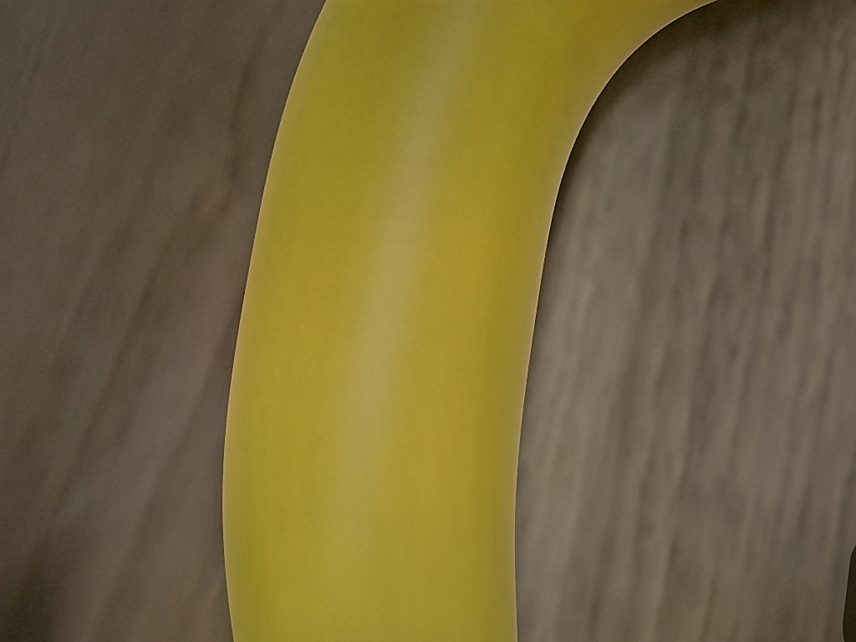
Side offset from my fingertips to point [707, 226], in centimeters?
4.5 centimeters to the right.
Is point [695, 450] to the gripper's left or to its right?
From what I can see, right.
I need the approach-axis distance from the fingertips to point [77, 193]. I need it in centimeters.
5.6 centimeters or so.
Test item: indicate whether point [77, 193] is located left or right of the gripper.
Hmm, left.
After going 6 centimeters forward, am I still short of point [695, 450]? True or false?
False
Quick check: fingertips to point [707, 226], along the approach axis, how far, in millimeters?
Approx. 55 millimeters.
